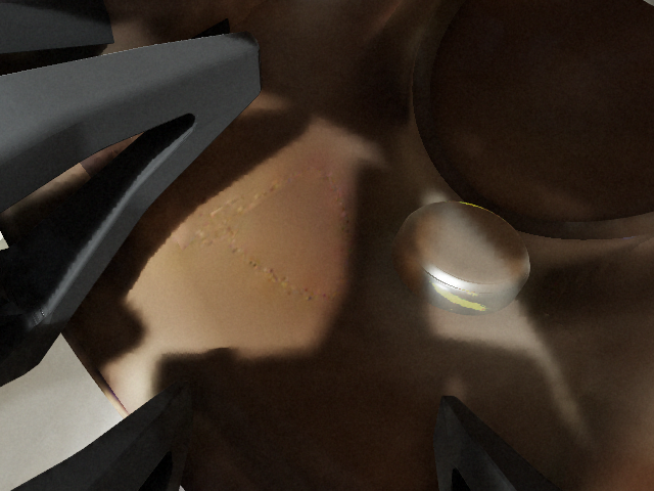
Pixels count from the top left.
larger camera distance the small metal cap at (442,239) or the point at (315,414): the small metal cap at (442,239)
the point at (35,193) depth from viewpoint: 3.8 in
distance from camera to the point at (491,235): 6.4 in
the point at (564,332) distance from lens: 5.9 in
